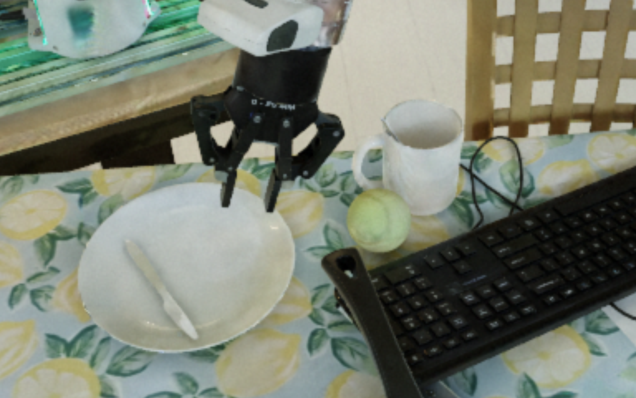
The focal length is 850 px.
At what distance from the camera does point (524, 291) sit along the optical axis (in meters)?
0.808

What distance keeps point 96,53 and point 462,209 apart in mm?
530

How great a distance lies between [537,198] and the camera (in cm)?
94.4

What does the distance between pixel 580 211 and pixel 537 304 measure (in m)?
0.149

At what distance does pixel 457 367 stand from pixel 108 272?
0.364 metres

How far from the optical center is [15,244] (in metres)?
0.923

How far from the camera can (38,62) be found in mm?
1163

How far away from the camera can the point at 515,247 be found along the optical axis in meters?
0.850

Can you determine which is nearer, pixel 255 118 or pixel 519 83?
pixel 255 118

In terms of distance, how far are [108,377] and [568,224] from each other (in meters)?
0.478

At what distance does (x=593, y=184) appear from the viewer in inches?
36.61

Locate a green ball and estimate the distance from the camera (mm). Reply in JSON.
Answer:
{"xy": [376, 208], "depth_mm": 853}

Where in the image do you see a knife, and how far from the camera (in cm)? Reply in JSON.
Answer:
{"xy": [134, 251], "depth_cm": 88.1}

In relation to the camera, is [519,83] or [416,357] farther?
[519,83]

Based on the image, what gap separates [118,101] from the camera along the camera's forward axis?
112.2cm

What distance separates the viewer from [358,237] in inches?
34.10

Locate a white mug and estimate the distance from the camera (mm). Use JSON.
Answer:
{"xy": [438, 150], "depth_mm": 859}

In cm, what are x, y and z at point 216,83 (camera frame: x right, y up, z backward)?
(-14.0, 15.8, -115.9)

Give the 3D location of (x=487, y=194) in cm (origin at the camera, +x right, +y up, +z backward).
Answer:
(18.8, 0.5, -95.0)

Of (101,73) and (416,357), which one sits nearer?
(416,357)
